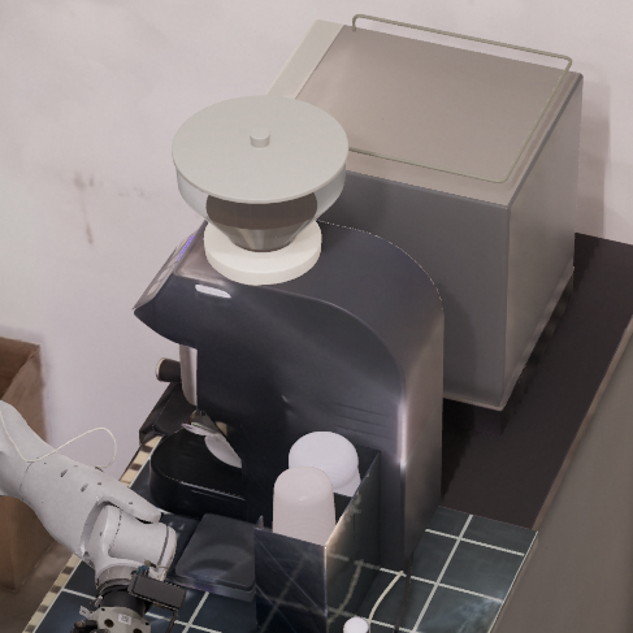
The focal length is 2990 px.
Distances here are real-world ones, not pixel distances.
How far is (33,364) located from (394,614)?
56.45 inches

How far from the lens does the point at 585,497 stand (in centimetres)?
464.1

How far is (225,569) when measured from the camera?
4192 mm

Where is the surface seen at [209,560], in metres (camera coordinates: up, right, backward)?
(-0.345, -0.150, -4.207)

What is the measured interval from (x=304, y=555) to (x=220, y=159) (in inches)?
21.21

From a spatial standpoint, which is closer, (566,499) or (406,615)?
(406,615)

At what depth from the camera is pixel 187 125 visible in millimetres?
3979

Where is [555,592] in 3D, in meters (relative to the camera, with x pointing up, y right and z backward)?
(-0.423, 0.367, -4.584)

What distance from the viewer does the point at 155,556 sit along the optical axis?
3.85 metres

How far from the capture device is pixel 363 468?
13.528ft

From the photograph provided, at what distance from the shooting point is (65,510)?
3.91 m

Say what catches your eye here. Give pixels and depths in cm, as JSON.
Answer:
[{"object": "black cup holder", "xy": [325, 585], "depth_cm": 399.0}]

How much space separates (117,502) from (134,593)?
0.698ft

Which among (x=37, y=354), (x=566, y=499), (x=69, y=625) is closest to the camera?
(x=69, y=625)

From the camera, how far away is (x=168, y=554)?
385.1cm

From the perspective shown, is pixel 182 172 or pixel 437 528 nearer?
pixel 182 172

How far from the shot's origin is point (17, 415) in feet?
13.30

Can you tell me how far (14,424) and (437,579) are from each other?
648mm
